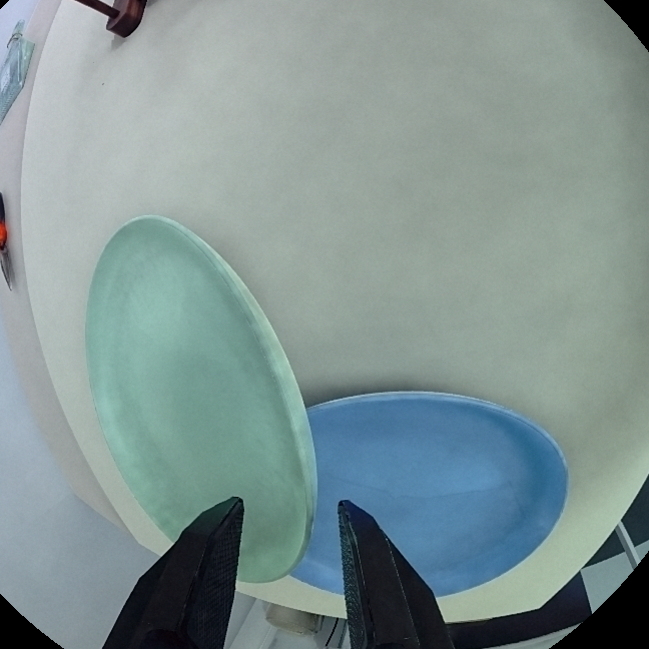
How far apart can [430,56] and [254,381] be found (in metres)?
0.158

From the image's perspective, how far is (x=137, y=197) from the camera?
13.5 centimetres

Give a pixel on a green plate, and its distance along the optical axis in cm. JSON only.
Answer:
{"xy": [170, 404], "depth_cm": 14.2}

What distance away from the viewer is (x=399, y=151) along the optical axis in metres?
0.101

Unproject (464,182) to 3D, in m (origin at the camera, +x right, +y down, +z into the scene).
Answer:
(0.057, -0.056, 0.099)

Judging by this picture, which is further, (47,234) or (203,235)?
(47,234)

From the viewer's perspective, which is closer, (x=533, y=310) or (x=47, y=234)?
(x=533, y=310)

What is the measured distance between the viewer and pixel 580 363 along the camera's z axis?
0.104m

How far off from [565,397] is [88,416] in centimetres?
37.8

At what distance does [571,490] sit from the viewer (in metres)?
0.121

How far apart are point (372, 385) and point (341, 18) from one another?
180 mm

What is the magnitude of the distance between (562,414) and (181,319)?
0.652 ft

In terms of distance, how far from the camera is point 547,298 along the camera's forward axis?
0.335 ft

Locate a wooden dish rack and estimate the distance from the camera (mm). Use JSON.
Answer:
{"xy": [129, 22], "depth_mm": 90}

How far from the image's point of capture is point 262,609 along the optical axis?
958 millimetres

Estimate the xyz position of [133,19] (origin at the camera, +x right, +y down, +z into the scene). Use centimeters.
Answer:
(-13.5, -21.8, 9.1)

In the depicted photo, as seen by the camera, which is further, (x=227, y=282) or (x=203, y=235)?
(x=203, y=235)

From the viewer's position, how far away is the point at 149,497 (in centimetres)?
15.4

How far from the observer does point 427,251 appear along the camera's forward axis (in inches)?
4.35
